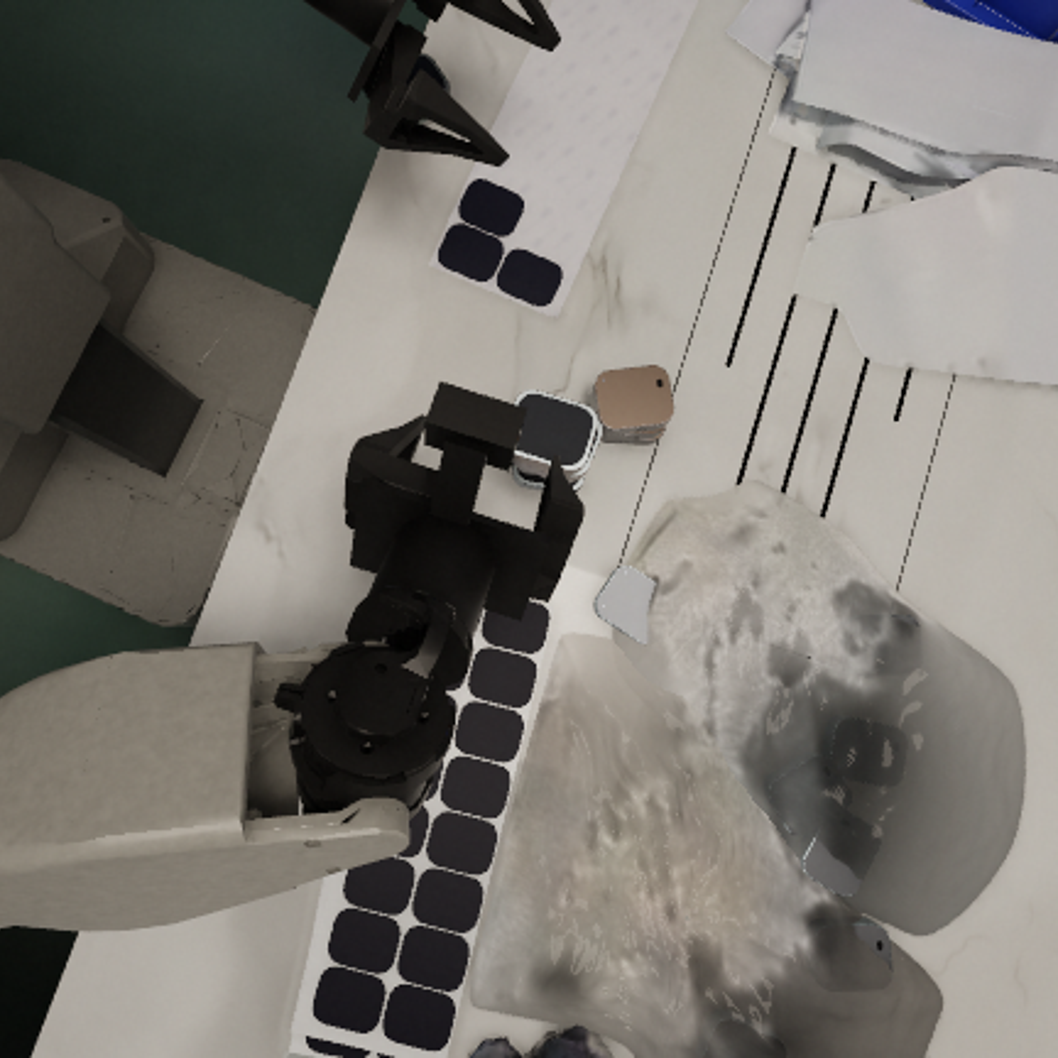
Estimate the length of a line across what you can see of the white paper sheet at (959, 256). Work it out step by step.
True span ≈ 15.3 cm
Endpoints: (950, 372), (966, 184)
Span in pixels = √((966 − 950)² + (372 − 184)²) = 189 px
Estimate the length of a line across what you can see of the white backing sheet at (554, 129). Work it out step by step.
True span ≈ 11.7 cm
Endpoints: (502, 106), (626, 161)
Span in pixels = √((626 − 502)² + (161 − 106)²) = 136 px
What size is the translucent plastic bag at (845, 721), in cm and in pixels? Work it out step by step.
True span ≈ 37.0 cm
Endpoints: (639, 541), (1003, 860)
Span in pixels = √((1003 − 639)² + (860 − 541)²) = 484 px
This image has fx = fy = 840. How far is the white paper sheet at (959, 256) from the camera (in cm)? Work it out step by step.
Distance from the camera = focal length × true span / span in pixels = 840 × 15.3 / 189 = 68.0 cm
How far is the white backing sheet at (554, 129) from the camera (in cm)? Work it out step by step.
Distance from the camera = focal length × true span / span in pixels = 840 × 11.7 / 136 = 72.3 cm
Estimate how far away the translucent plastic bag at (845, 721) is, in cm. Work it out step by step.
Distance from the camera = focal length × true span / span in pixels = 840 × 37.0 / 484 = 64.2 cm
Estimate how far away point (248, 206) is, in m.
1.489
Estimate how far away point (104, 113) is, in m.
1.506
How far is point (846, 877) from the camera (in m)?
0.631
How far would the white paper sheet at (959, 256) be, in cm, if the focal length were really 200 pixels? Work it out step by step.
Distance from the camera = focal length × true span / span in pixels = 200 × 15.3 / 189 = 16.2 cm
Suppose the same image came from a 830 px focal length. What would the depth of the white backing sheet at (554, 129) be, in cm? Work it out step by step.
Distance from the camera = focal length × true span / span in pixels = 830 × 11.7 / 136 = 71.4 cm
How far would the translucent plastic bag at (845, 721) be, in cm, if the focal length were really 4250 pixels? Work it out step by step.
Distance from the camera = focal length × true span / span in pixels = 4250 × 37.0 / 484 = 324.9 cm
